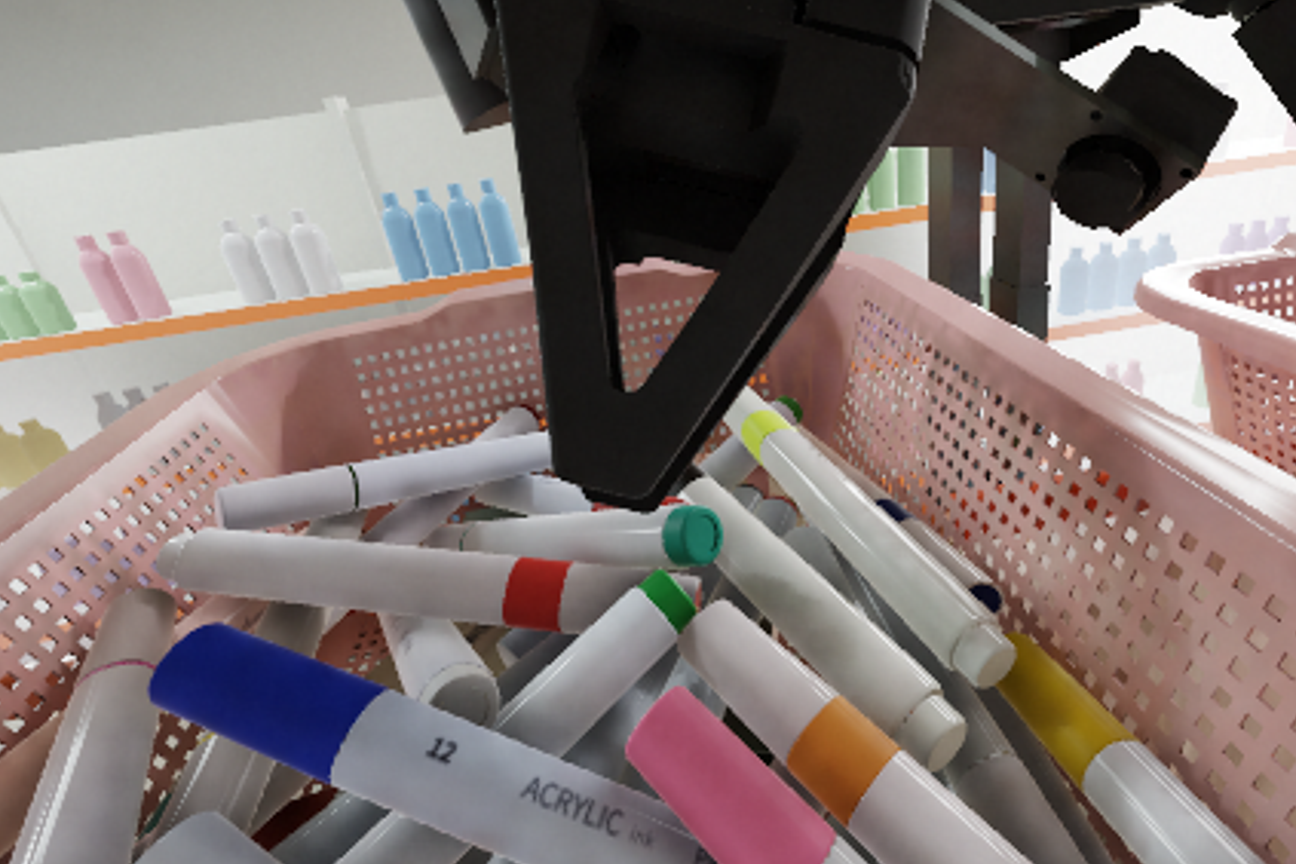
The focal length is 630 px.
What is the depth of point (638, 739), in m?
0.09
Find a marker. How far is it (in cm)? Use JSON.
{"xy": [932, 831], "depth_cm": 9.4}
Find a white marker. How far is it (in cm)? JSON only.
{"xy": [372, 736], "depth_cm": 9.3}
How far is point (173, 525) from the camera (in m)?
0.18
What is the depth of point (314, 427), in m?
0.24
